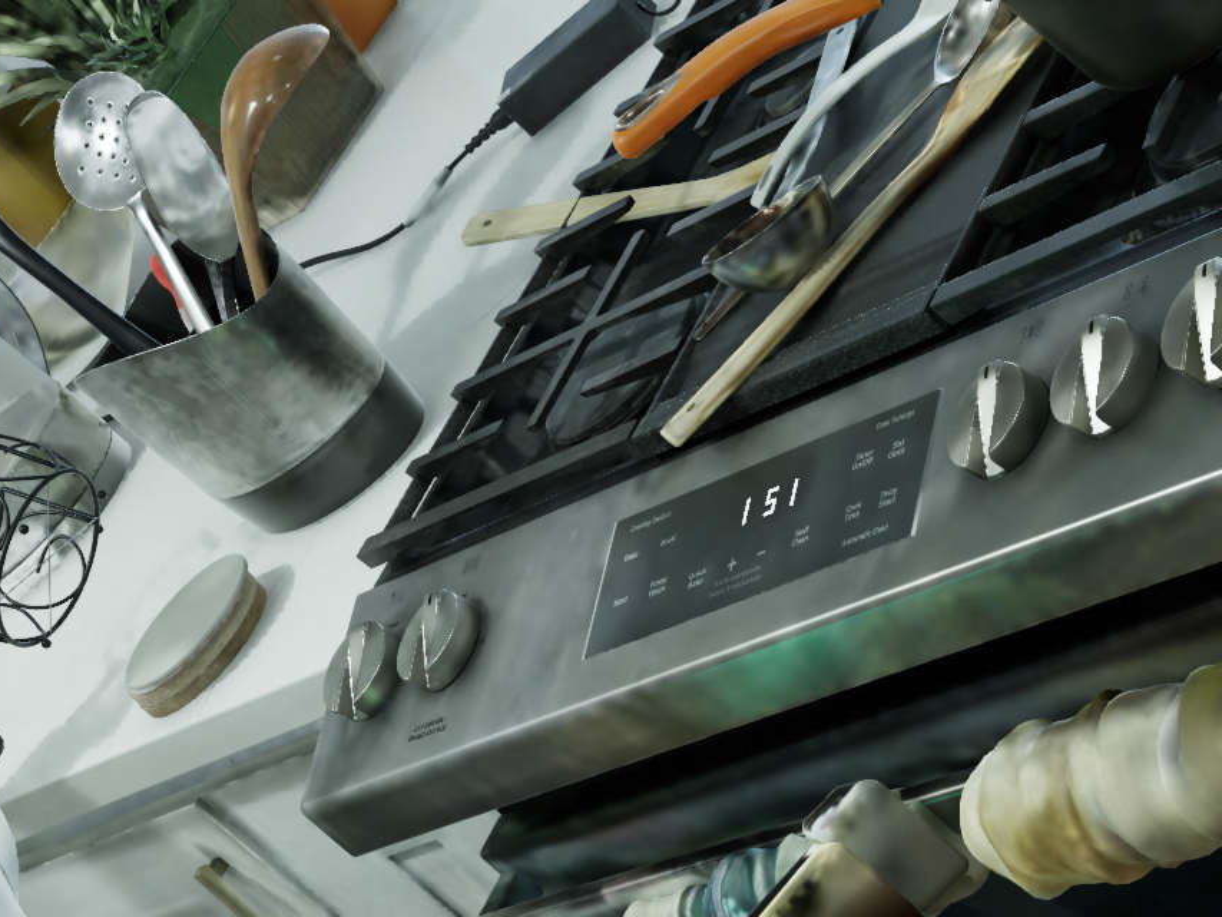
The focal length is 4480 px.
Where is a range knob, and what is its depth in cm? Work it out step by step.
Location: (1100, 384)
Endpoints: (1074, 429), (1135, 326)
Size in the image = sqrt((1135 - 1074)**2 + (429 - 326)**2) = 120 px
Real size ~ 5.2 cm
Depth = focal length * real size / size in the image = 4480 * 5.2 / 120 = 194.1 cm
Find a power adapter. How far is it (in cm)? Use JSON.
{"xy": [536, 90], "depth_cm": 287.2}
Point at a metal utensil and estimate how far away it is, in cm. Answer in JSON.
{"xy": [759, 244], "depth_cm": 222.0}
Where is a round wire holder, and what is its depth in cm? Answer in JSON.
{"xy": [23, 644], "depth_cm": 272.5}
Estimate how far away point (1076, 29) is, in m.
2.052
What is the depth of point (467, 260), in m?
2.814
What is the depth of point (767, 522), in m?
2.156
